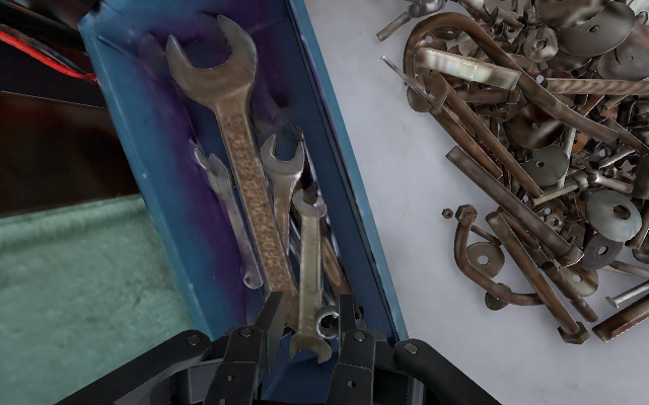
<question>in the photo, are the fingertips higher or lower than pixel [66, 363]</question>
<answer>In the photo, the fingertips appear higher than pixel [66, 363].</answer>
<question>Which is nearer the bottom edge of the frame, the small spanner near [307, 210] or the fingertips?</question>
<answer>The fingertips are nearer the bottom of the frame than the small spanner near [307, 210].</answer>
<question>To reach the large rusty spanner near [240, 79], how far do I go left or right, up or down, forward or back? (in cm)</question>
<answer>Getting the fingertips onto the large rusty spanner near [240, 79] requires moving 4.8 cm to the left, 13.0 cm up and 4.7 cm forward.</answer>
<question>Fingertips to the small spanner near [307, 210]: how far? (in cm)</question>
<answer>Measured at the fingertips, my distance to the small spanner near [307, 210] is 6.6 cm.</answer>
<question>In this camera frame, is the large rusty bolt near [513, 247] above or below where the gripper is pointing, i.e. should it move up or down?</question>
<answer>In the wrist camera frame, the gripper points at the large rusty bolt by going up.</answer>
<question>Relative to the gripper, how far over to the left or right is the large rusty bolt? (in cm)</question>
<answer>Centering the tool tip on the large rusty bolt calls for a sideways translation of 12.7 cm to the right.</answer>
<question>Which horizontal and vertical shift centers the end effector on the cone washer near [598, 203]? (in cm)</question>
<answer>Centering the claw on the cone washer near [598, 203] means moving it 17.3 cm to the right and 5.3 cm up.</answer>
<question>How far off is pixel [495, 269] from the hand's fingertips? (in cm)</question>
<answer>Right now, pixel [495, 269] is 13.8 cm from the gripper tips.</answer>
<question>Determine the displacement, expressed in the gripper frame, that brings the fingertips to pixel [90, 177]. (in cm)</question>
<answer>For the jaws to reach pixel [90, 177], they need to travel 12.3 cm to the left, 7.0 cm up and 1.1 cm forward.</answer>
